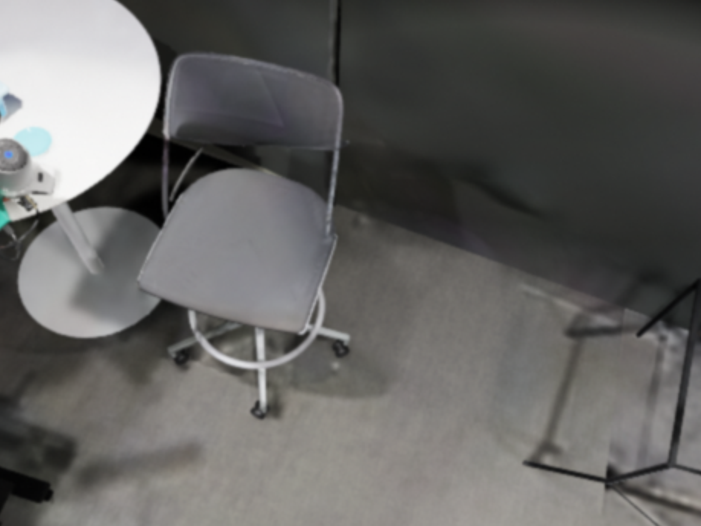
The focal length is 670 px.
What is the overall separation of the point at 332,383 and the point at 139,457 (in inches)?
29.58

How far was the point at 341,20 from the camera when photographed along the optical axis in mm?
2138

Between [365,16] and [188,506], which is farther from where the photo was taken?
[188,506]

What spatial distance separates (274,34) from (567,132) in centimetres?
105.0

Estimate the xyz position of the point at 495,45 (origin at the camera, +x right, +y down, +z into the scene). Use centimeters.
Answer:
(43.4, -65.0, 198.9)

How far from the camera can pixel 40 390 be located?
256.0cm

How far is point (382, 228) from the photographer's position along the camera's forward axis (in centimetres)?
299.2

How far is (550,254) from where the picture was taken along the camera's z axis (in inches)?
108.34

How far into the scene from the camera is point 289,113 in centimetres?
185.2

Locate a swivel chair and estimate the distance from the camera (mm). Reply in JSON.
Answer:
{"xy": [261, 275], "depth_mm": 1956}

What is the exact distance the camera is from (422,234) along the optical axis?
9.796ft

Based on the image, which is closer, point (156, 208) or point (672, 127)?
point (672, 127)

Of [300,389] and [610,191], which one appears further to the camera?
[300,389]

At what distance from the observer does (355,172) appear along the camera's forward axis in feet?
9.128

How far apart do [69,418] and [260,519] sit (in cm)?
80.2

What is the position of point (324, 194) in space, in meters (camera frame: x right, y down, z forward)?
(-0.114, -0.303, 2.999)

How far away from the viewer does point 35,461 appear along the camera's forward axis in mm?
2438

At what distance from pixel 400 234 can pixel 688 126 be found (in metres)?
1.318
